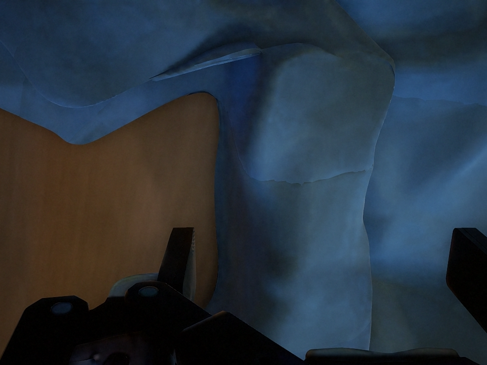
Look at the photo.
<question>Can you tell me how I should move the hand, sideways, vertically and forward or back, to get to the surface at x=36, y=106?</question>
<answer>Left: 10.5 cm, up: 4.3 cm and forward: 3.1 cm.</answer>
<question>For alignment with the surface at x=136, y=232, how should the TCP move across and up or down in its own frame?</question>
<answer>Left: 7.2 cm and down: 1.4 cm.</answer>
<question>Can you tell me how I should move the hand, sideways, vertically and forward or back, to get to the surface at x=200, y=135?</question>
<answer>Left: 4.2 cm, up: 3.1 cm and forward: 3.3 cm.</answer>
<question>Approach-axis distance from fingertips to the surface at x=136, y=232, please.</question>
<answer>4.0 cm.</answer>
